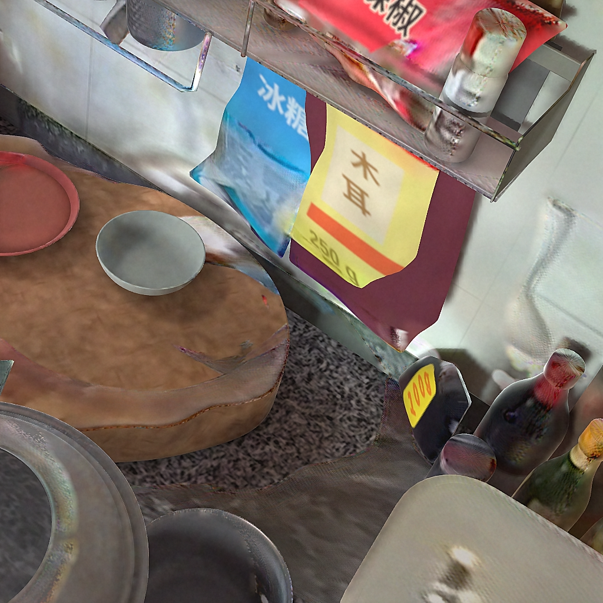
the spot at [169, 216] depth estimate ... 1194 mm.
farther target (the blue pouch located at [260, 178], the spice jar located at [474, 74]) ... The blue pouch.
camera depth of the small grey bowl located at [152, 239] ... 1199 mm.
